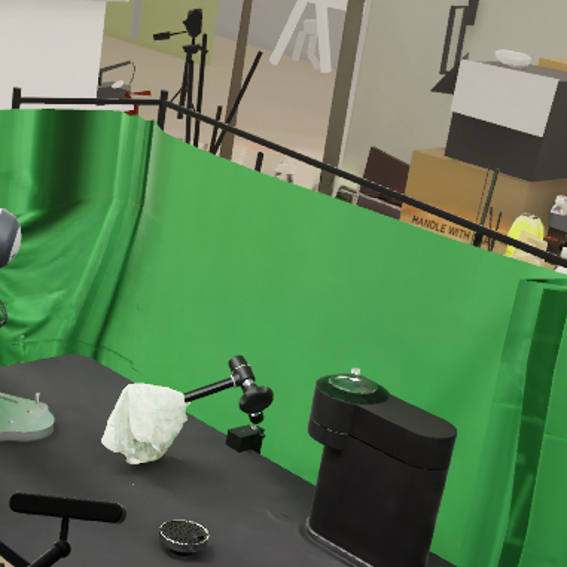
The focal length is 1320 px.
1. How far off is the black jointed arm stand located at [253, 404] from whoever took this picture (feet)? Return JSON.
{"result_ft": 8.4}
2. How far off is the black coffee machine located at [399, 490] from whoever took this picture (feet)? Return JSON.
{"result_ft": 7.6}
3. How much more remote from the camera is the flat pegged plate located at [14, 409] than the point at [186, 543] (feet)? Return JSON.
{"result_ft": 1.5}
4. From the camera's point of view, is the point at [139, 521] more than 20 feet away? Return JSON.
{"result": false}
5. What's the camera's distance to the point at [369, 411] (feet)? Return JSON.
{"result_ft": 7.6}
